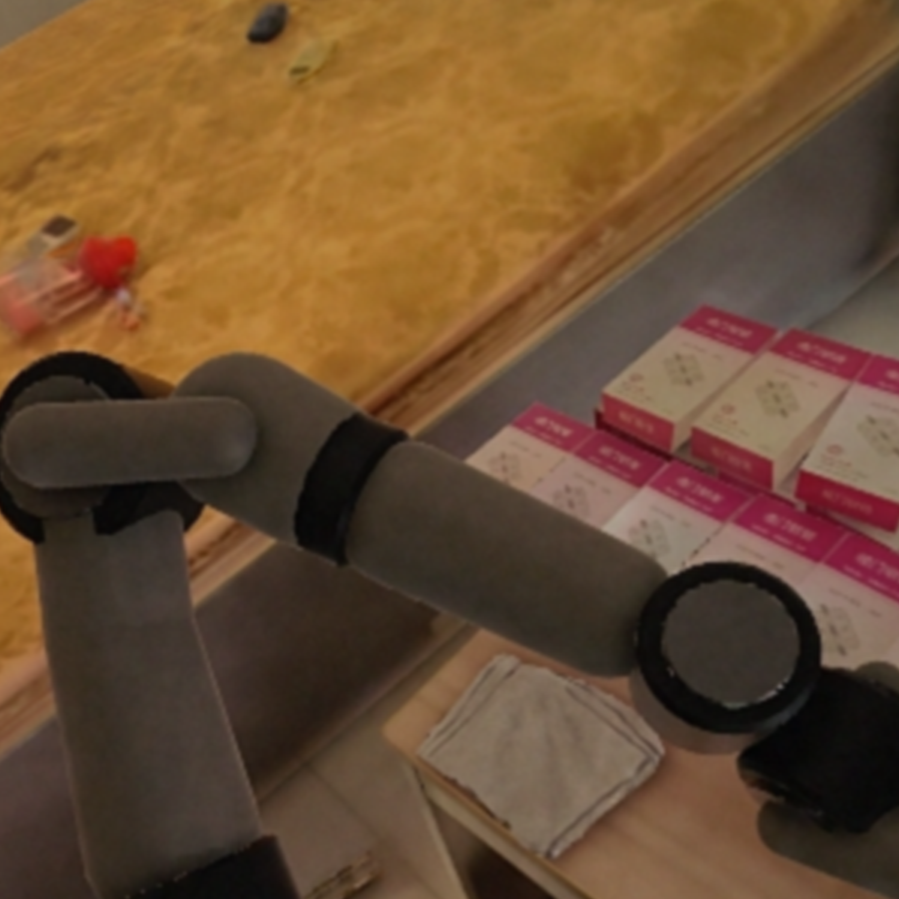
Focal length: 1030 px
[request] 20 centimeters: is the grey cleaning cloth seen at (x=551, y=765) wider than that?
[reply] no
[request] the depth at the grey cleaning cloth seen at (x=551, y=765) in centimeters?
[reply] around 69.4 centimeters
